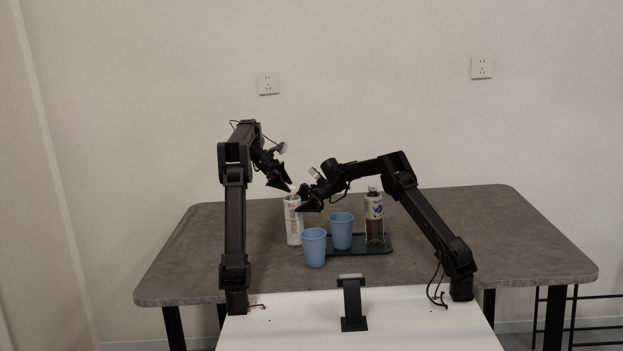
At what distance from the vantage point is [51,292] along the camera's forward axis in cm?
202.9

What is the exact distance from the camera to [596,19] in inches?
75.31

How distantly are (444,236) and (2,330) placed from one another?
1550mm

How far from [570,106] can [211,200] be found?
155.8 cm

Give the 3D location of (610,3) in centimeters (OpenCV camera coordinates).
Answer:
(114.9, -66.0, 189.4)

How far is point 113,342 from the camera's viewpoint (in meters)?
2.392

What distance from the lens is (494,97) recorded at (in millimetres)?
2010

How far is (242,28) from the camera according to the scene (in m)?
1.948

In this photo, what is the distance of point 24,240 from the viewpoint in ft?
6.146

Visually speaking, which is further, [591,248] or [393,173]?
[591,248]

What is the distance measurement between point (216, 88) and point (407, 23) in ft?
2.654

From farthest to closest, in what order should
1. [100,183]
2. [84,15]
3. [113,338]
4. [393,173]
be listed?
[113,338]
[100,183]
[84,15]
[393,173]

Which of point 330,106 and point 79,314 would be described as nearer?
point 330,106

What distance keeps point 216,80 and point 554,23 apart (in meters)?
1.354

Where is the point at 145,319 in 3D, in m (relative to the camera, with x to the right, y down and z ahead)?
(-0.797, 0.687, 2.359)

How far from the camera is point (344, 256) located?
5.253 ft

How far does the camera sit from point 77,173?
2.145m
